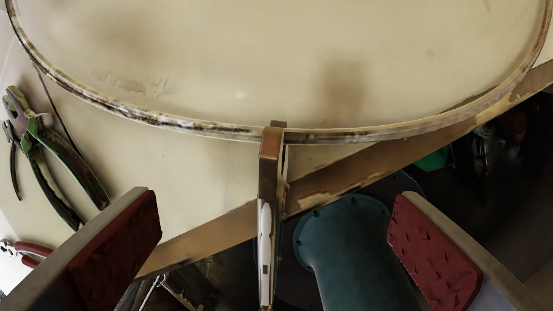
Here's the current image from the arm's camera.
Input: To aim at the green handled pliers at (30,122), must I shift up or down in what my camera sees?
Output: Up.
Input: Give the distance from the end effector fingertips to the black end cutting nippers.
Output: 27 cm.
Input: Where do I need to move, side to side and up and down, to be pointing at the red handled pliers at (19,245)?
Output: 32 cm to the left / 10 cm down.
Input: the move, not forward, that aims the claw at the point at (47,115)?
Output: 18 cm to the left / 4 cm up.
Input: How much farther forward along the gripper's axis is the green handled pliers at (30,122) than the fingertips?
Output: 7 cm.
